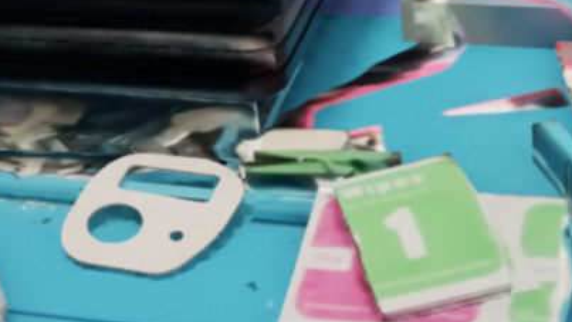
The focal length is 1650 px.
(1) Give me the range from the camera to the green strip near (288, 169). I need it in cm.
Solution: 32.4cm.
(2) Where along the depth axis is the surface at (530, 219), counting from the camera? I need it in cm.
Solution: 30.7cm.
(3) Estimate the camera's range to the wipes packet near (530, 256). I need it in cm.
Solution: 30.0cm.
(4) What is the depth value of the wipe sachet near (412, 251)? I need it in cm.
Solution: 30.1cm.
(5) How much distance separates the camera from the surface at (163, 168)? I need it in cm.
Solution: 33.3cm.
